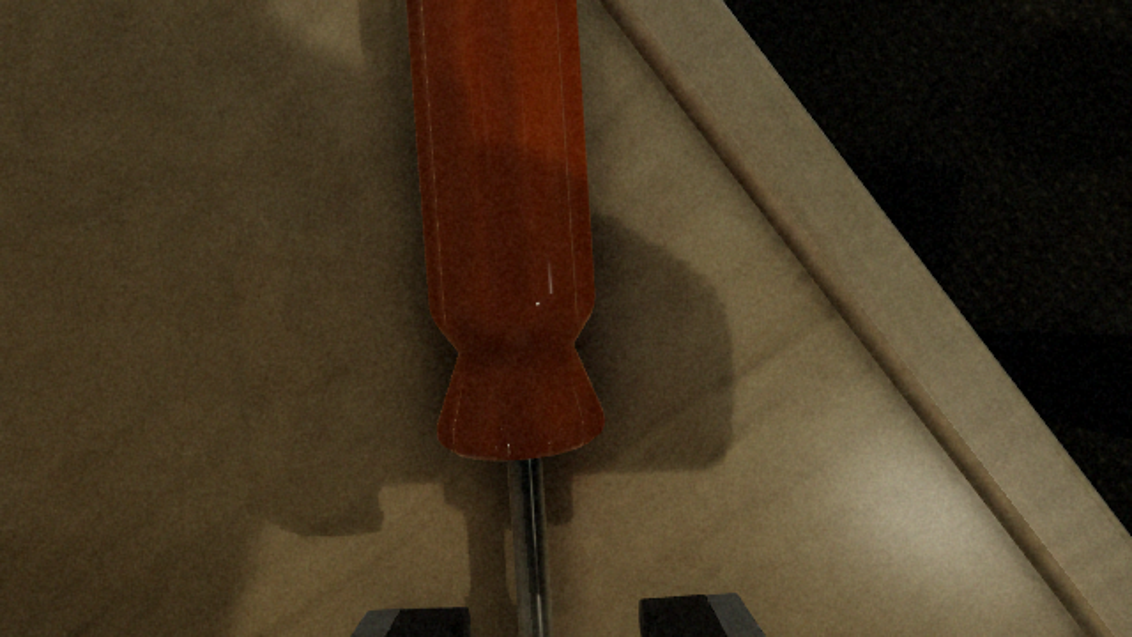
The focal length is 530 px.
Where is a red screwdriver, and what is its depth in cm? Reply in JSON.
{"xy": [501, 312], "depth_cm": 8.4}
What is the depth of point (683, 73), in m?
0.110
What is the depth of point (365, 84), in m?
0.113
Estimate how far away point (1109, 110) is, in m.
0.819
